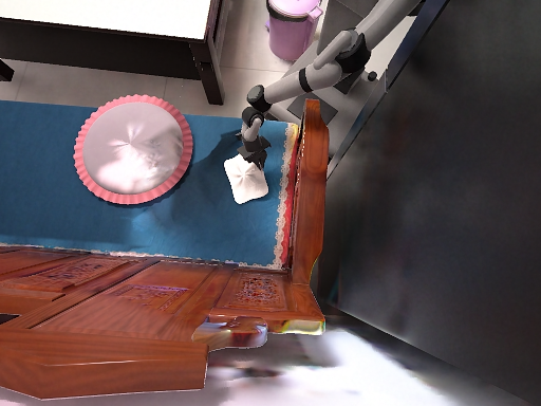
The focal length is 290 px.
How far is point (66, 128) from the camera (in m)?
1.14
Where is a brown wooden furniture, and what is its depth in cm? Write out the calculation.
Location: (312, 179)
Edge pixels: (303, 284), (315, 99)
Size in the image = sqrt((315 - 303)**2 + (284 - 99)**2) = 185 px
True size ~ 55.2 cm
Depth = focal length * true size / size in the image = 290 * 55.2 / 185 = 86.5 cm
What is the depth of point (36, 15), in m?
1.15
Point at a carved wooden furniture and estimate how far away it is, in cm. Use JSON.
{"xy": [198, 307], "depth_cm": 57.7}
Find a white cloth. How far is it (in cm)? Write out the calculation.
Location: (248, 177)
Edge pixels: (230, 182), (263, 171)
Size in the image = sqrt((263 - 230)**2 + (182 - 171)**2) = 35 px
True size ~ 13.1 cm
Depth = focal length * true size / size in the image = 290 * 13.1 / 35 = 108.5 cm
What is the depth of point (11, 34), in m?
1.26
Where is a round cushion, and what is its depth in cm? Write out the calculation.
Location: (114, 145)
Edge pixels: (73, 149), (192, 149)
Size in the image = 192 - 73 = 119 px
True size ~ 43.6 cm
Depth = focal length * true size / size in the image = 290 * 43.6 / 119 = 106.3 cm
